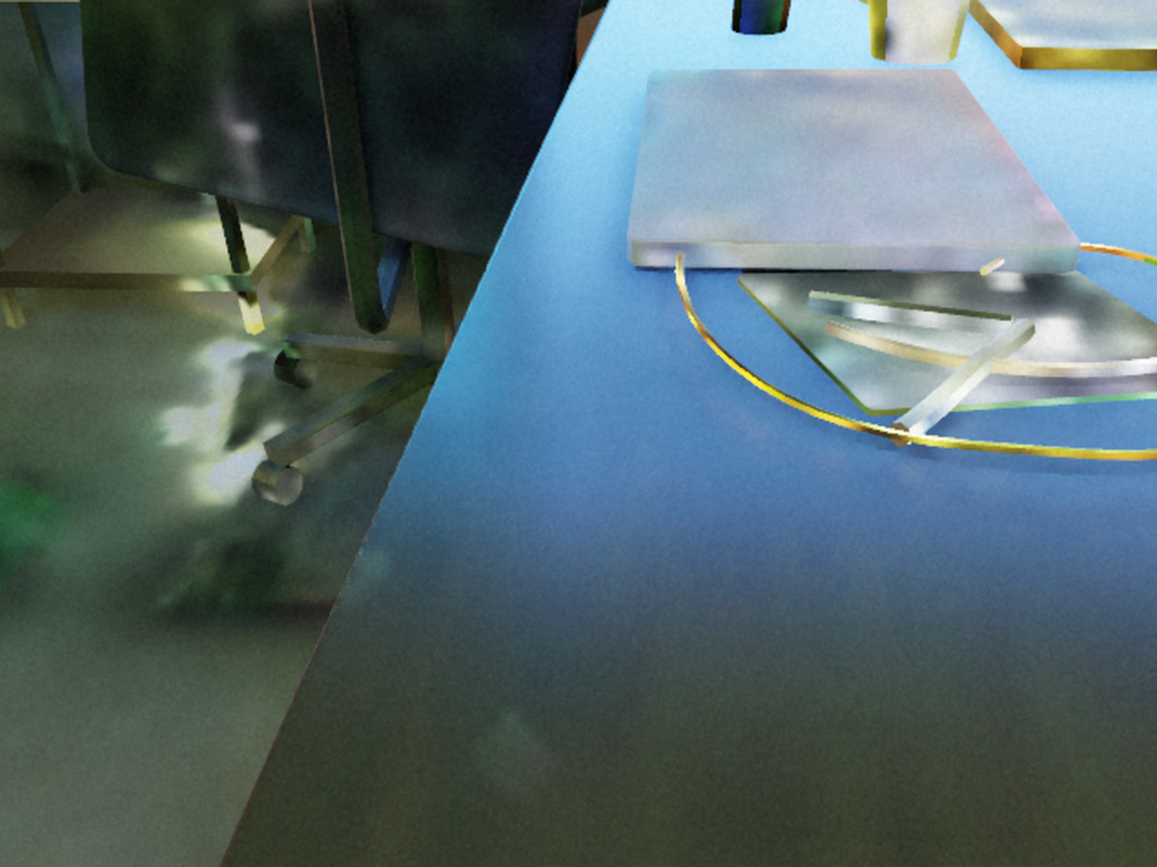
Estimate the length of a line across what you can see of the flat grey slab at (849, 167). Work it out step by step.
Real size ≈ 20.7 cm
Edge pixels: (636, 164), (1029, 171)
Size in pixels = √((1029 − 636)² + (171 − 164)²) = 393 px
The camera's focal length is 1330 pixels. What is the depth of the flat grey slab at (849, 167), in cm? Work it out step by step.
Distance = focal length × real size ÷ size in pixels = 1330 × 20.7 ÷ 393 = 70.1 cm
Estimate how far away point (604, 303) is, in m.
0.613
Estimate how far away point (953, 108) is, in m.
0.788
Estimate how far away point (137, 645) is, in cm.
159.1
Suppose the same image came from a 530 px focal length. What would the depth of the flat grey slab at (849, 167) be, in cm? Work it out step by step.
Distance = focal length × real size ÷ size in pixels = 530 × 20.7 ÷ 393 = 27.9 cm
